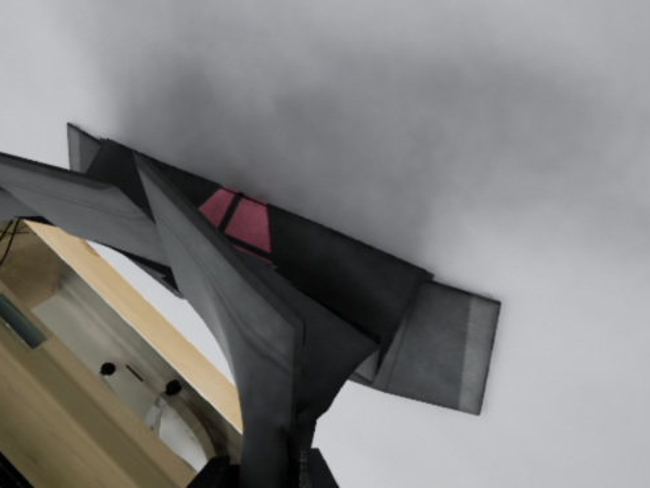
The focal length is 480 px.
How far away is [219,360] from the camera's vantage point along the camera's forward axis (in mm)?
476

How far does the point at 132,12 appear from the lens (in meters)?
0.320

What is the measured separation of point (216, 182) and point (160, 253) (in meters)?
0.183

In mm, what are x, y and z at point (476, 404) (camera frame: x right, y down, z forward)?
(102, 109, 328)

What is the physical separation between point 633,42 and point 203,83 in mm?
241

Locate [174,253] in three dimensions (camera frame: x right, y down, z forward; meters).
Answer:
(-0.051, 0.003, 0.158)

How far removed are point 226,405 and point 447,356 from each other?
1.030ft

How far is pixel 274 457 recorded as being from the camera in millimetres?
120

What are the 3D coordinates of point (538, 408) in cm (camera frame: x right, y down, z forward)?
(13.6, 10.5, 31.1)

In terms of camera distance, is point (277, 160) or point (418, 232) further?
point (277, 160)

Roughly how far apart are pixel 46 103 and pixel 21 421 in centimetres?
124.1

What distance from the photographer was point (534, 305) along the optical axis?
0.913 feet

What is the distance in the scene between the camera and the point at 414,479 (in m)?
0.409

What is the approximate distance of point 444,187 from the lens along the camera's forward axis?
27.1 centimetres

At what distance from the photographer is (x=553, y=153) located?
0.236 metres

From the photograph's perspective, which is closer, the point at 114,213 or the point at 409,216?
the point at 114,213

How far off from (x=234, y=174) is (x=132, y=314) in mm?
293

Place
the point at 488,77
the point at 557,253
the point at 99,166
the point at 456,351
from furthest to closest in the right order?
the point at 99,166 → the point at 456,351 → the point at 557,253 → the point at 488,77

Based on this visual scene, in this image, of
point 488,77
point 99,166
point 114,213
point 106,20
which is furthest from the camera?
point 99,166

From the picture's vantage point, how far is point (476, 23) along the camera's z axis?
22.5 cm

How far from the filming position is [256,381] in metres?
0.122

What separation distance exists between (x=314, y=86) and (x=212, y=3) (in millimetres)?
82
